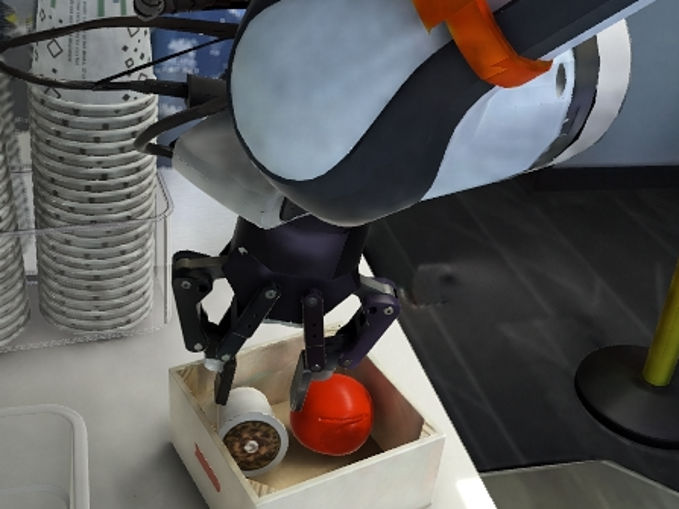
Give me the range from the camera to point <620, 485>. I need it in cm. Say it as you would aloud. one hundred eighty-three centimetres
nearer the camera? the stanchion at pixel <631, 407> or point <442, 313> the stanchion at pixel <631, 407>
Determine whether point <467, 307> is positioned farther from the camera than point <122, 0>. Return a boolean. true
how far away is point <290, 108> from the camera in this shot
I need it in cm. Say it as you would aloud. thirty-one centimetres
